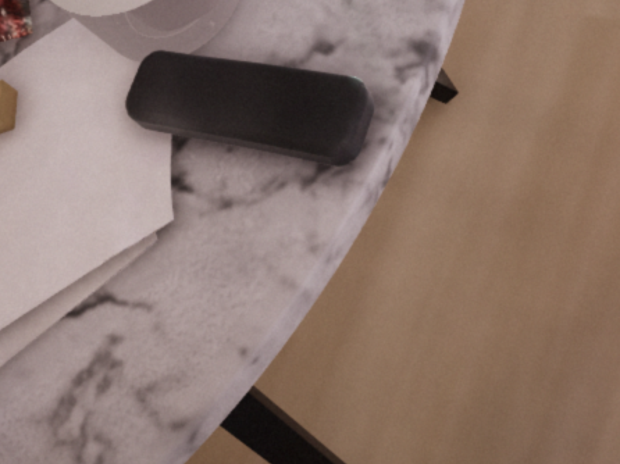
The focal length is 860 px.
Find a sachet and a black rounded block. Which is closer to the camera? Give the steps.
Sachet: at (7, 17), depth ≈ 50.1 cm
Black rounded block: at (313, 125), depth ≈ 37.6 cm
Comparison: 37.6 < 50.1
Answer: black rounded block
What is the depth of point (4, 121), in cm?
45.8
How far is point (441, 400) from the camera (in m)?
1.06
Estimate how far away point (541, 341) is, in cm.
104.6
